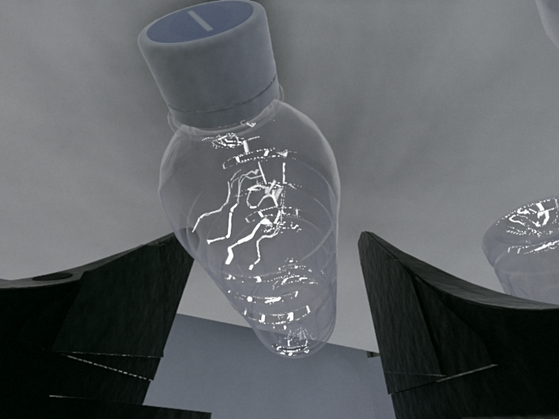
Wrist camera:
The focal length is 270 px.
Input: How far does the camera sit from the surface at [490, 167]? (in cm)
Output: approximately 13.3 cm
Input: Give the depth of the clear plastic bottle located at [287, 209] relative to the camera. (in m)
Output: approximately 0.075 m
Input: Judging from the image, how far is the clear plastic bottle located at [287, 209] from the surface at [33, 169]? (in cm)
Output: approximately 16.0 cm
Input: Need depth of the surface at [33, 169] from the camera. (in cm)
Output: approximately 15.2 cm
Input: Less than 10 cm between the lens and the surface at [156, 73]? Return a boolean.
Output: true
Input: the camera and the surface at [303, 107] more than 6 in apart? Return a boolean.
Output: false
